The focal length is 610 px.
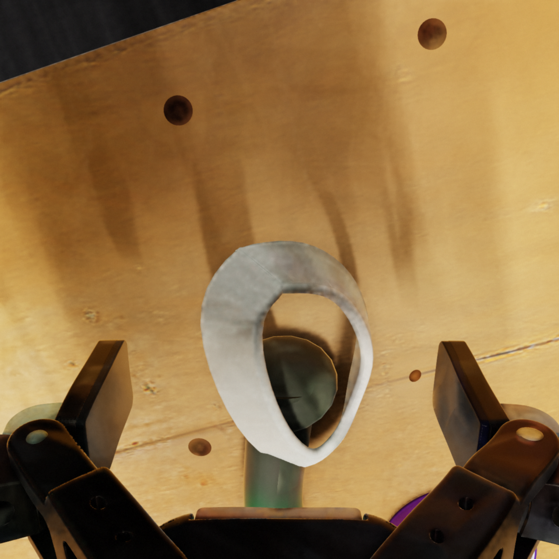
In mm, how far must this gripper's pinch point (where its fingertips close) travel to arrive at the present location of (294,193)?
52

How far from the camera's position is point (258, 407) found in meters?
0.18

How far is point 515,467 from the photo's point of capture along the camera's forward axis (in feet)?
0.37

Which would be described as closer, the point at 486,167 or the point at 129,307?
the point at 486,167

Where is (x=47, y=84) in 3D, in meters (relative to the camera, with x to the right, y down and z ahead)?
(-0.071, -0.060, 0.186)

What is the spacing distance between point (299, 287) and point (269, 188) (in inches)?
2.29

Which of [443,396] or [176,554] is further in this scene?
[443,396]

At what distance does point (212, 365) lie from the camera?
17.6 cm

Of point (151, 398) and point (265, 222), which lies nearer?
point (265, 222)

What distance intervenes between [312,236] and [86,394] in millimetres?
97

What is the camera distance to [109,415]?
0.491 feet

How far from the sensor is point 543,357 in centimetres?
22.7

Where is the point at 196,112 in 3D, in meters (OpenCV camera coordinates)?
(-0.026, -0.052, 0.190)

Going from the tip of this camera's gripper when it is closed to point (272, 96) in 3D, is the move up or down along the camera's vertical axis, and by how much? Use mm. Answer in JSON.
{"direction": "up", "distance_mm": 76}

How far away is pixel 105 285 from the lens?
21.5 centimetres

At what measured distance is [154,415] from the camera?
239 mm

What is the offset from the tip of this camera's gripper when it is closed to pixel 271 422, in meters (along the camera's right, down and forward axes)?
(-0.003, 0.025, 0.006)

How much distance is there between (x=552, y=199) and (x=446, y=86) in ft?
0.17

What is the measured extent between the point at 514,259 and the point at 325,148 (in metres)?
0.08

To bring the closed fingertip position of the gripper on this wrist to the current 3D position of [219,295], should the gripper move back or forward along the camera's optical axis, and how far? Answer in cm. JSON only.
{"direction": "back", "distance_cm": 2.5}

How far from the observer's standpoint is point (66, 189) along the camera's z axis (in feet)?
0.66

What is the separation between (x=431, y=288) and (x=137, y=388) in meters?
0.12

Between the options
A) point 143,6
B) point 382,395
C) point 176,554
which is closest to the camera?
point 176,554

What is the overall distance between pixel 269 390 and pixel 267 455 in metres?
0.05

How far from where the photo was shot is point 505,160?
19.6 centimetres

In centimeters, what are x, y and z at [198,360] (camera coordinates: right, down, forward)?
(-3.1, 3.0, 22.8)

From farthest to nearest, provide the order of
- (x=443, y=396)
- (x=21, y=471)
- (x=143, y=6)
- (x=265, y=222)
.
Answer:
1. (x=143, y=6)
2. (x=265, y=222)
3. (x=443, y=396)
4. (x=21, y=471)
